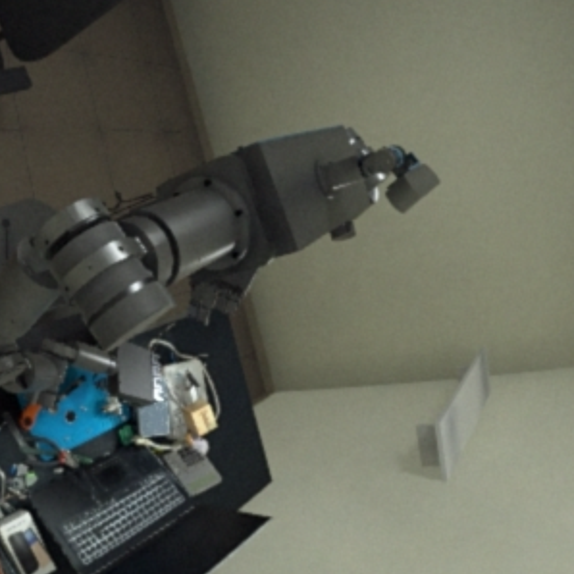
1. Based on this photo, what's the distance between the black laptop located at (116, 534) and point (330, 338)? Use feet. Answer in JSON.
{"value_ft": 6.0}
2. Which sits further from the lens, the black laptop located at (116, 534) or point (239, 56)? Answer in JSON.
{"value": "point (239, 56)"}
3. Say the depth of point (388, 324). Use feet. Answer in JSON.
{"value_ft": 8.2}
